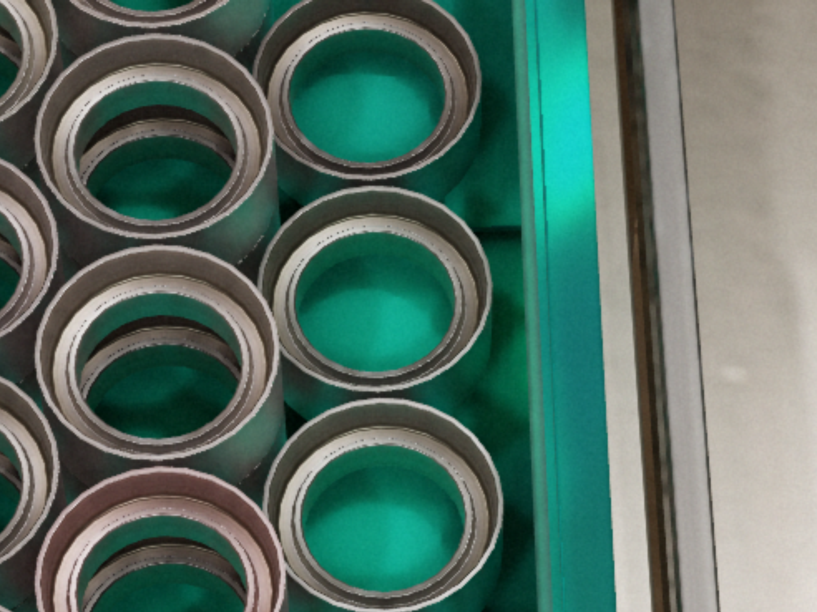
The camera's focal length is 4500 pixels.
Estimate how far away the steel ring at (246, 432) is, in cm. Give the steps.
Actual size ≈ 7.0 cm
Edge pixels: (36, 367), (280, 364)
Size in the image = √((280 − 36)² + (367 − 364)²) = 244 px
Depth = focal length × actual size / size in the image = 4500 × 7.0 / 244 = 129.1 cm
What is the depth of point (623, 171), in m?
1.402
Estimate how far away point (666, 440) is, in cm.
135.5
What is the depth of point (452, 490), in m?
1.327
